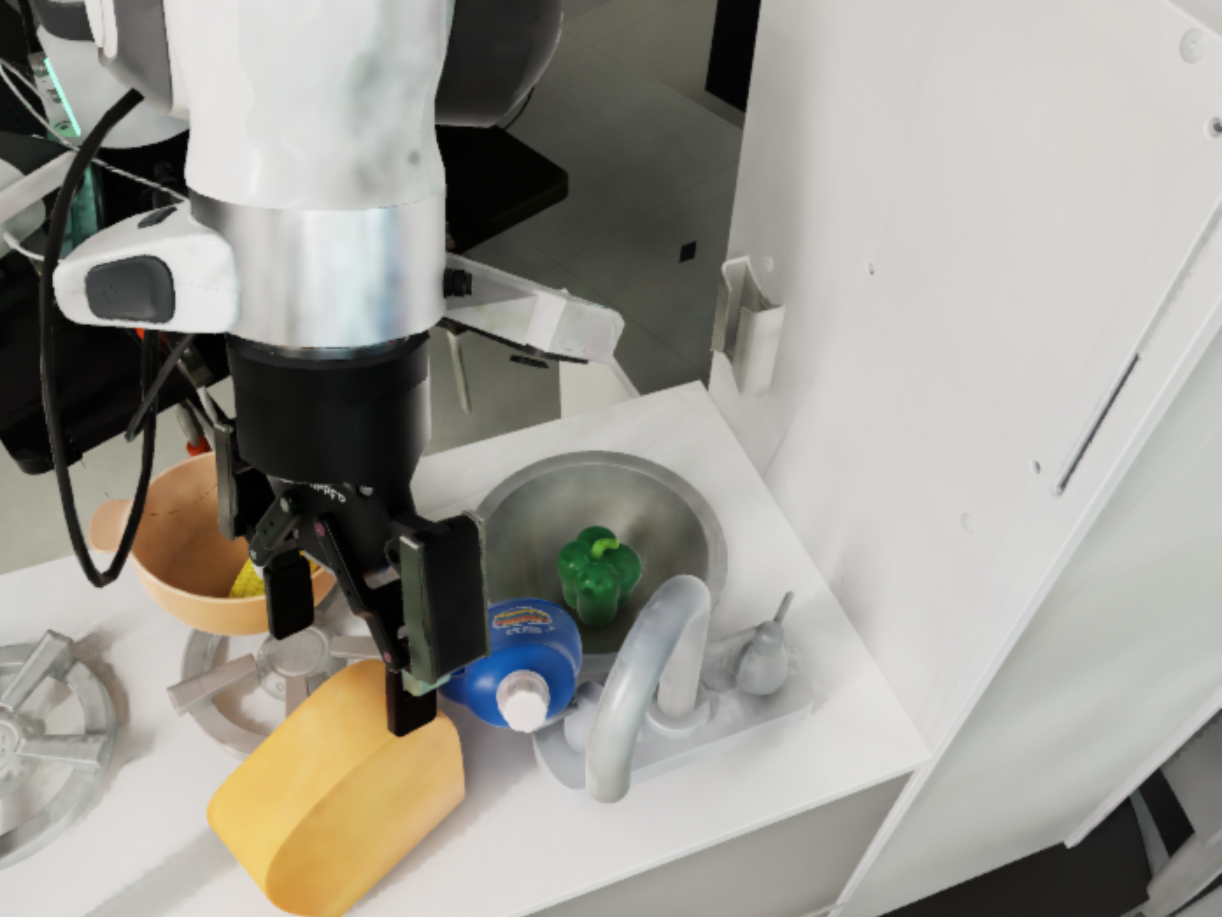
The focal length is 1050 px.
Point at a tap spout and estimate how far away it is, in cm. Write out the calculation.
Pixel: (665, 660)
Opposite edges: (601, 802), (699, 580)
Span in the image = √((699 − 601)² + (802 − 580)²) = 243 px
Actual span ≈ 10.6 cm
Distance from the camera = focal length × actual span / span in the image = 1050 × 10.6 / 243 = 45.8 cm
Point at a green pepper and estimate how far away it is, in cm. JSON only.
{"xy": [595, 588], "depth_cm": 63.8}
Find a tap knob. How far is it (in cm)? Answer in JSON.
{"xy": [768, 637], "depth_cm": 53.7}
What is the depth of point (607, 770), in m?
0.437
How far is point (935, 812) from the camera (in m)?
0.680
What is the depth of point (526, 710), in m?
0.475
